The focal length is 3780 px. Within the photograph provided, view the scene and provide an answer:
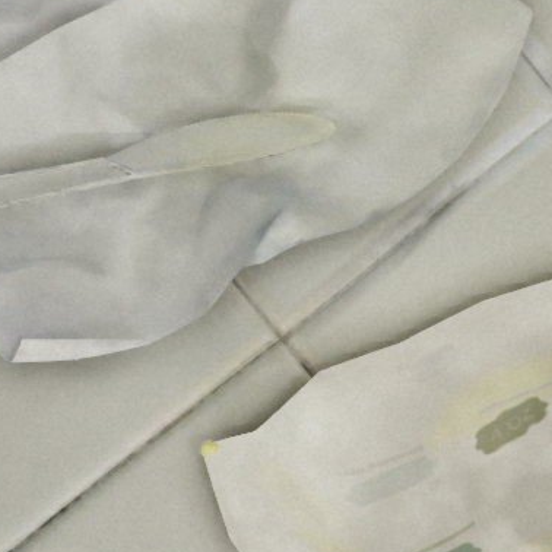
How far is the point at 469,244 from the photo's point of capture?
112.1cm

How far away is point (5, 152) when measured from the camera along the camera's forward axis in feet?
3.674

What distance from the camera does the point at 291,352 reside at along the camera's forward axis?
111.5 centimetres

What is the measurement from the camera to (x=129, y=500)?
1102 millimetres

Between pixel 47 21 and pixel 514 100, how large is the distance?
14.2 cm

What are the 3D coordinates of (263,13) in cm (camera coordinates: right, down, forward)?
(-0.4, -7.8, 112.2)

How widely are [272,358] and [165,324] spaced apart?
33 millimetres

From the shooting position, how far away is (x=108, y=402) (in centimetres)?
110.8

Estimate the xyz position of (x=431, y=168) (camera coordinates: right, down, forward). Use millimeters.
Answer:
(46, -32, 1121)

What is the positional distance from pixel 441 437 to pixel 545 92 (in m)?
0.111

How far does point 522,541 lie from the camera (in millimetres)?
1101

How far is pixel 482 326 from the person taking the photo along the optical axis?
3.616ft

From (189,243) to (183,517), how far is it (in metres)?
0.081

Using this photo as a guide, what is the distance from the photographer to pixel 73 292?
3.639ft
